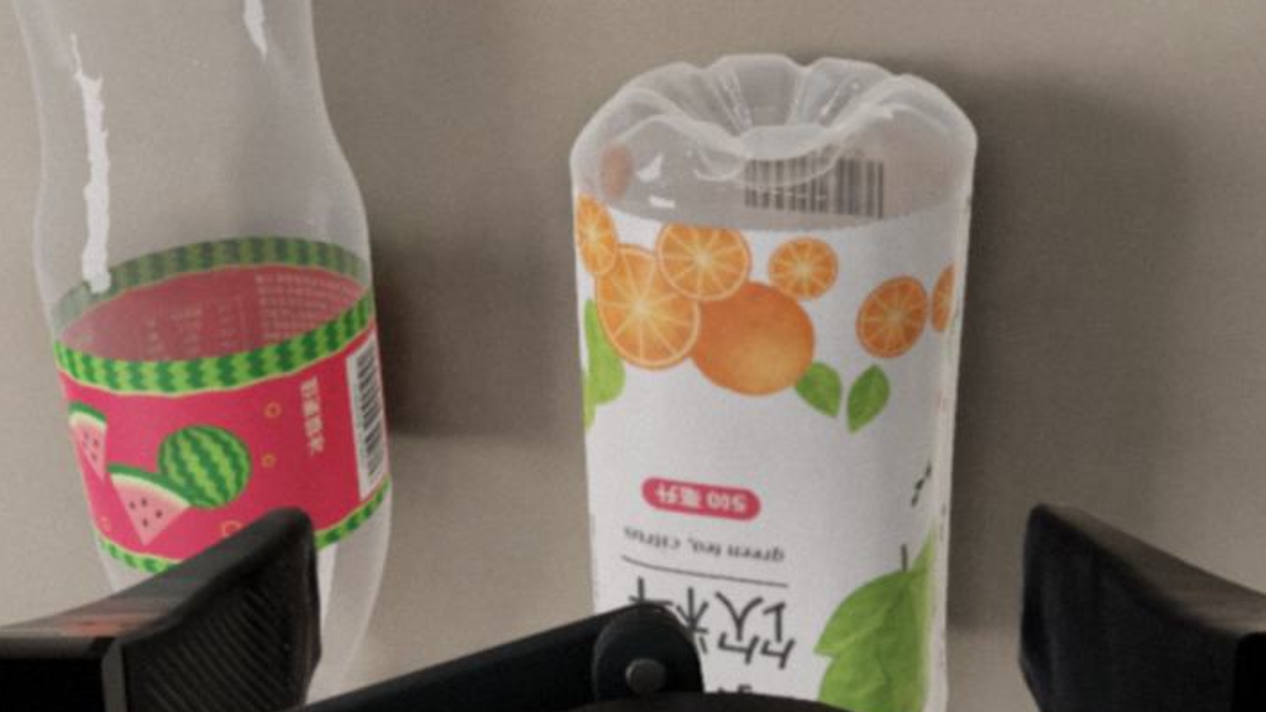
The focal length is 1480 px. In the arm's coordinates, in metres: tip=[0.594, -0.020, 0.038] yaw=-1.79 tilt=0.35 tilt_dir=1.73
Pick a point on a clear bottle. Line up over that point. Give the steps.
Clear bottle: at (161, 186)
Going straight down, the gripper lands at: (742, 448)
Gap right in the image ≈ -0.107 m
Gap up in the image ≈ 0.031 m
Image right, in the arm's axes = (cos(yaw), sin(yaw)) = (cos(-1.79), sin(-1.79)) = (-0.217, -0.976)
Image up, in the arm's axes = (-sin(yaw), cos(yaw)) = (0.976, -0.217)
Move = gap right × image right + gap up × image up = -0.107 × (-0.217, -0.976) + 0.031 × (0.976, -0.217) = (0.053, 0.098) m
Goal = tip + move = (0.594, -0.020) + (0.053, 0.098) = (0.647, 0.078) m
Distance to move = √(0.053² + 0.098²) = 0.111 m
Lined up before moving (within 0.02 m)? 0.111 ≥ 0.02, so no
